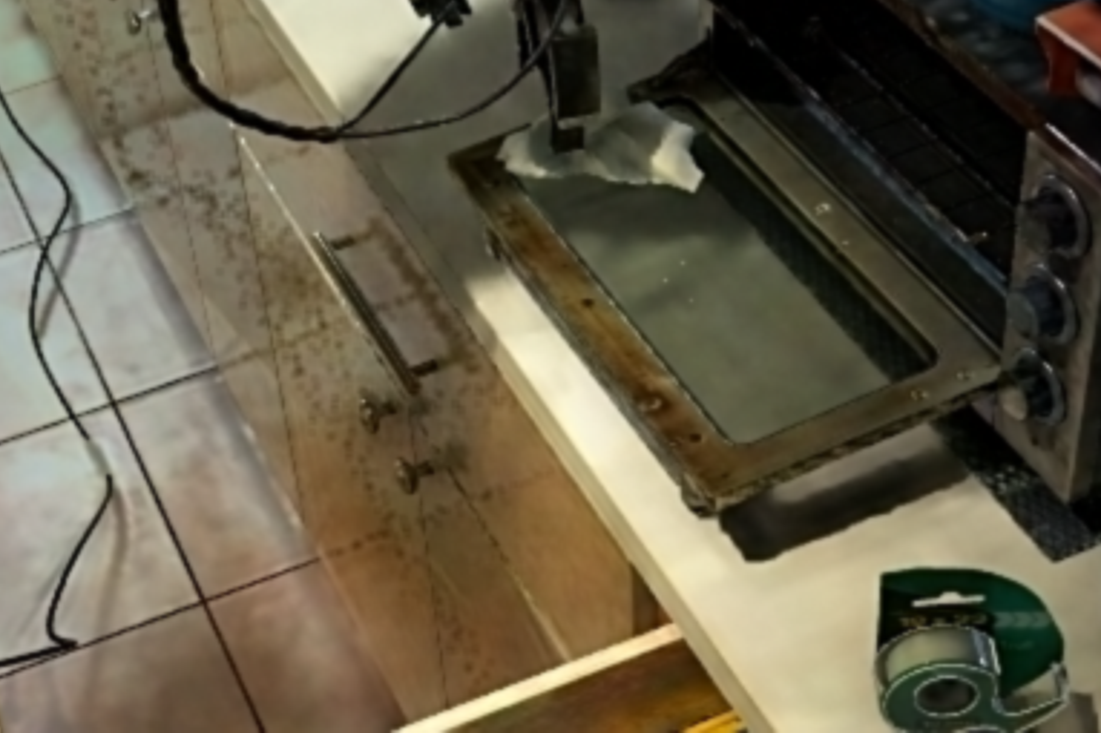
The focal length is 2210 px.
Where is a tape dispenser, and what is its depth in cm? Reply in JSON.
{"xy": [935, 676], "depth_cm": 111.4}
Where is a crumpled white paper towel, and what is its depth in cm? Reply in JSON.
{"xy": [645, 142], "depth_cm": 139.8}
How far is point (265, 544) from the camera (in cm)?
255.6
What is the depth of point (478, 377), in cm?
151.0
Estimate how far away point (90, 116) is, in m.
2.981
